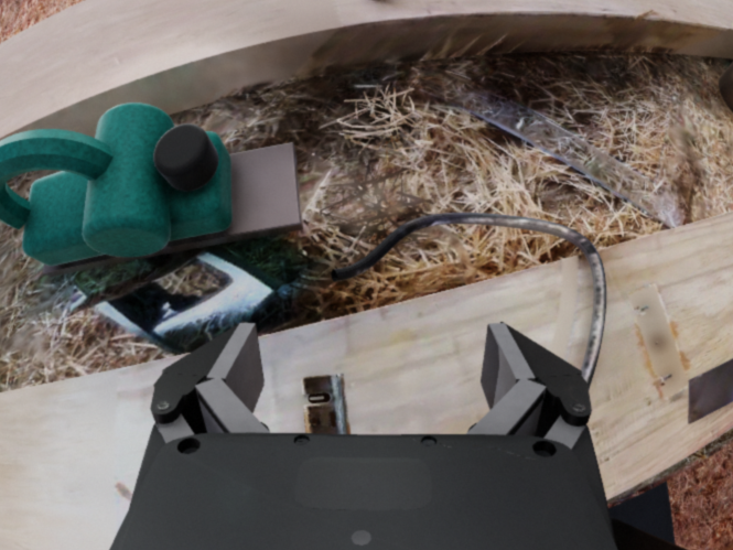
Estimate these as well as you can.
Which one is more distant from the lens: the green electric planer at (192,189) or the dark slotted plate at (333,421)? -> The green electric planer.
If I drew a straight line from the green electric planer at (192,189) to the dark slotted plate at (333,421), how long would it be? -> 0.190 metres.
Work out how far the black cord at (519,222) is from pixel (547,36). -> 0.231 metres.
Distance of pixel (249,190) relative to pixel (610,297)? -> 0.295 metres.
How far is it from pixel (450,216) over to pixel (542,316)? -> 0.110 metres.
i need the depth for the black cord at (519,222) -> 0.305 metres.
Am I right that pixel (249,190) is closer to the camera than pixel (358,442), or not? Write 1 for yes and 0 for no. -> 0
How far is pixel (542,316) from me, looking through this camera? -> 0.268 metres.
